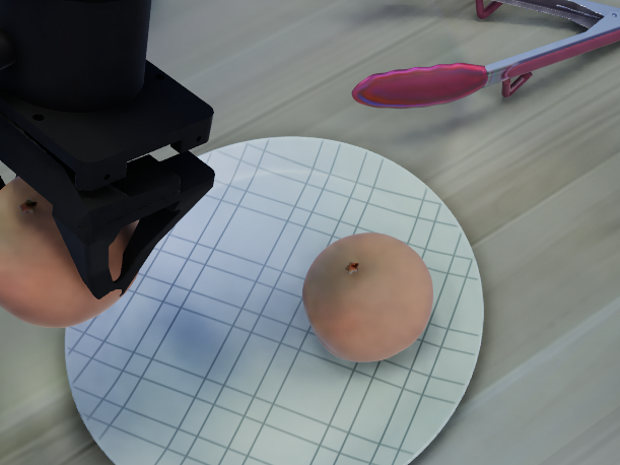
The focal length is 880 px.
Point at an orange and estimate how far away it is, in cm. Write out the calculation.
Pixel: (384, 281)
Edges: (310, 325), (427, 267)
Size in the image = sqrt((427 - 310)**2 + (325 - 267)**2) = 131 px
Actual size ~ 7.3 cm
Depth = focal length * actual size / size in the image = 880 * 7.3 / 131 = 49.0 cm
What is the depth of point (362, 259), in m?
0.480
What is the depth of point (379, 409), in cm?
50.2
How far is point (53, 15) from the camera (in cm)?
29.9
